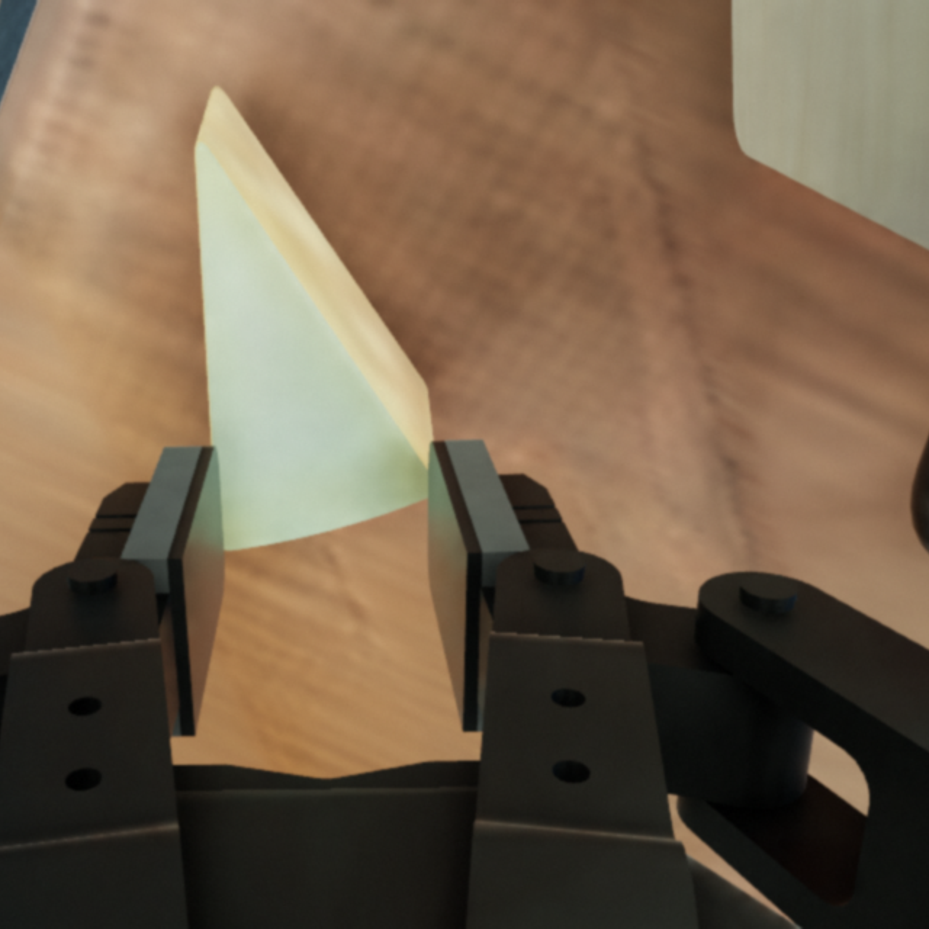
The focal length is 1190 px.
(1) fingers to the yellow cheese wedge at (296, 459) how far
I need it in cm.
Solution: 1.5
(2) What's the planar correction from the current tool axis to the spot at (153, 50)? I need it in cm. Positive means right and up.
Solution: [-2.7, 5.7]
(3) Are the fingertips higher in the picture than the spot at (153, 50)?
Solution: no
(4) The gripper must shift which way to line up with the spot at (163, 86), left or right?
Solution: left
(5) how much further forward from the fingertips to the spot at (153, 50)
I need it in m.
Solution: 0.052
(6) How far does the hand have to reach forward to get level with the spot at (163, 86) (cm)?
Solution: 5.2
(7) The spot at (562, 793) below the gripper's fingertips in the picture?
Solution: yes
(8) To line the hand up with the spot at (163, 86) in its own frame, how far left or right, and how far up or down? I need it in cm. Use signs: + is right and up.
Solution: [-2.6, 5.2]
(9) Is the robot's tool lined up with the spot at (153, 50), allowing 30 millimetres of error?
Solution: no
